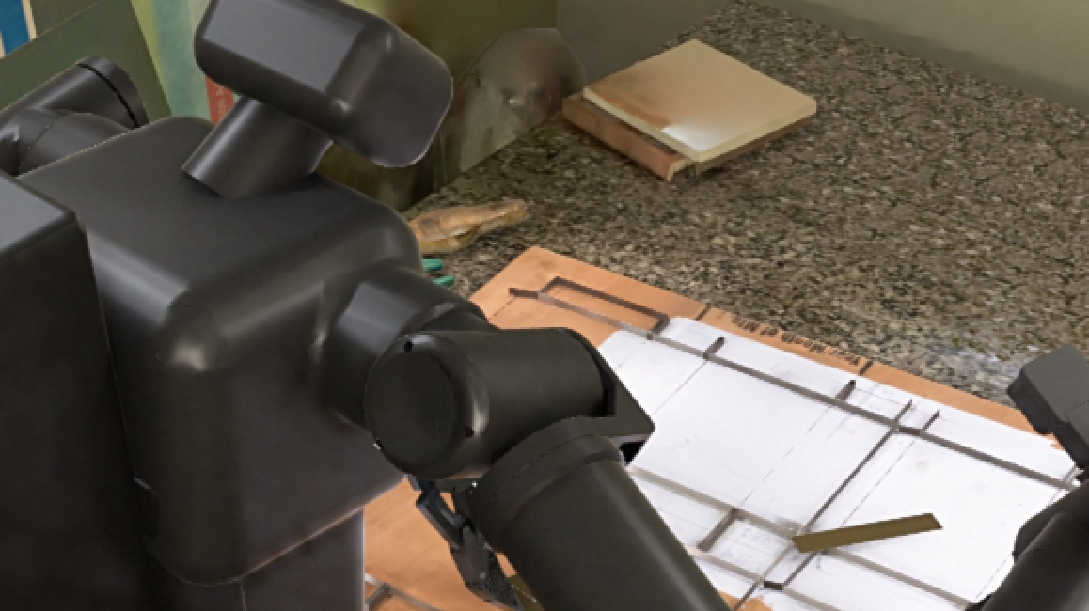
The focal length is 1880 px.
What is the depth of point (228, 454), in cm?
113.2
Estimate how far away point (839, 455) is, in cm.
171.1
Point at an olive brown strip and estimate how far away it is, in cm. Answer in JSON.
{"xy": [813, 542], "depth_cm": 161.5}
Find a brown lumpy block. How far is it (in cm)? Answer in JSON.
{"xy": [427, 230], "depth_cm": 203.3}
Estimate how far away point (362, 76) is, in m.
1.13
